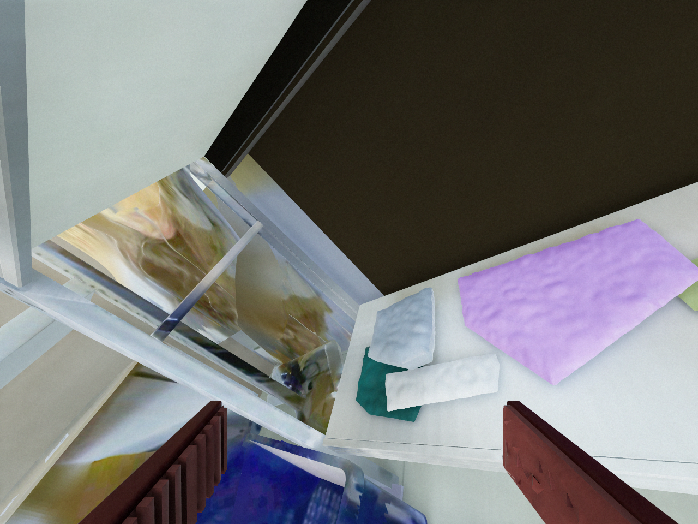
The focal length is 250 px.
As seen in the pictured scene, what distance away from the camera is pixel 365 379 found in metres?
0.562

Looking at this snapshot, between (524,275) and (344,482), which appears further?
(344,482)

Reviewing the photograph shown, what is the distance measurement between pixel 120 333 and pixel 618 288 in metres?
0.718

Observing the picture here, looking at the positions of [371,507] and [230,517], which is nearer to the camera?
[371,507]

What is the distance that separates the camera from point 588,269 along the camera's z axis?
389 mm

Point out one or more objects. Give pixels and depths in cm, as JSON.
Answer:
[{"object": "purple parcel", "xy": [611, 269], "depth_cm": 36.7}, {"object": "white flat packet", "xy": [457, 385], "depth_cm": 40.3}, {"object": "blue-grey crumpled parcel", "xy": [415, 325], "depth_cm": 48.2}]

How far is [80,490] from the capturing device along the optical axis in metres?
0.419

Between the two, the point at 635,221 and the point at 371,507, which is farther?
the point at 371,507

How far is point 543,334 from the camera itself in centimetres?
37.2

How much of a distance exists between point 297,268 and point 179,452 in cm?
68.4

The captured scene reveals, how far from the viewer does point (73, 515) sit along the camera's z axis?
39.8cm

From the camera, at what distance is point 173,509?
0.186 feet

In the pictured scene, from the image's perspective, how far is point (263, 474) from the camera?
69.6 cm

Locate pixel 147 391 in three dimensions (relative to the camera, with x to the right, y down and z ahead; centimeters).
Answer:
(-48.4, 31.1, 59.2)

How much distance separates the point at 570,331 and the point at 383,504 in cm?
45.3

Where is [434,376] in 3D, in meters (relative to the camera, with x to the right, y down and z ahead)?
(0.153, 0.204, 0.437)

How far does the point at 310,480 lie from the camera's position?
777mm

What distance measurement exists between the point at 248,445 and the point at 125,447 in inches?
11.58
